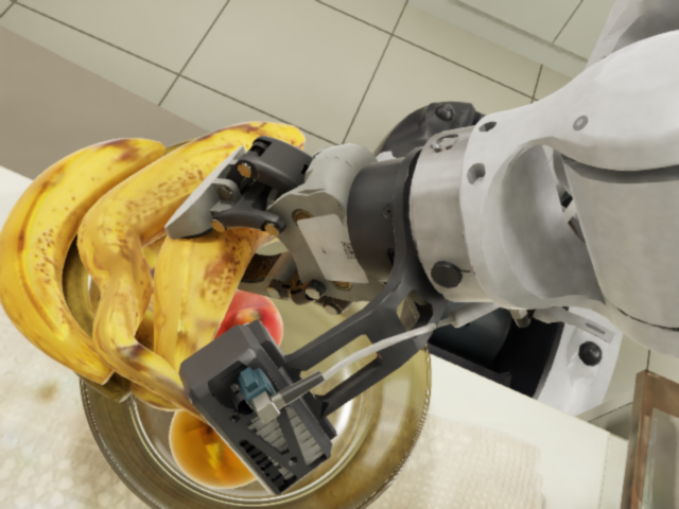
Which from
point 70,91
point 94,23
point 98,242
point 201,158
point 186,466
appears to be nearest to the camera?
point 98,242

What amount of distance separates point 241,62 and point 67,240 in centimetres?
159.9

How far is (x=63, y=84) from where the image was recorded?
172.1 cm

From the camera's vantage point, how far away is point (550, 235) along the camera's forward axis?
0.980 feet

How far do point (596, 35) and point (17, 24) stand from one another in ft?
5.234

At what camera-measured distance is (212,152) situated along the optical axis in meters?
0.420

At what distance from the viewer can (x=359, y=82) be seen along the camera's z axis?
77.42 inches

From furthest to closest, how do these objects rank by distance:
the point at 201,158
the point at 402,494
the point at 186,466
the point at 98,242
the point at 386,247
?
the point at 402,494 > the point at 186,466 > the point at 201,158 > the point at 98,242 > the point at 386,247

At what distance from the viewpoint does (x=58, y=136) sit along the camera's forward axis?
1652 millimetres

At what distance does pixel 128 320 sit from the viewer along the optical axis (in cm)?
33.7

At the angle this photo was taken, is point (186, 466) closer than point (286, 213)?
No

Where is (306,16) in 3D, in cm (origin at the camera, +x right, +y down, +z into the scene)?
(-9.8, -70.0, 203.4)

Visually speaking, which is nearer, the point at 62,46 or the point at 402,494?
the point at 402,494

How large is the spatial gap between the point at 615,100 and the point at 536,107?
4.1 cm

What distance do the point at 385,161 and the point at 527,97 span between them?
1.921 metres

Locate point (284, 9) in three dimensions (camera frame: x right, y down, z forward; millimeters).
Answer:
(-160, -720, 2028)

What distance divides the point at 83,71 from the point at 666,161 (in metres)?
1.773

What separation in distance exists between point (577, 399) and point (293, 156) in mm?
1109

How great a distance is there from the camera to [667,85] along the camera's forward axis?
8.19 inches

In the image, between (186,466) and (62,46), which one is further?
(62,46)

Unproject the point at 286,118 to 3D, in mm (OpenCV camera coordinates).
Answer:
(-140, -364, 1847)

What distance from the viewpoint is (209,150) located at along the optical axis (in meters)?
0.420

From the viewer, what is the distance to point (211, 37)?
1912 millimetres
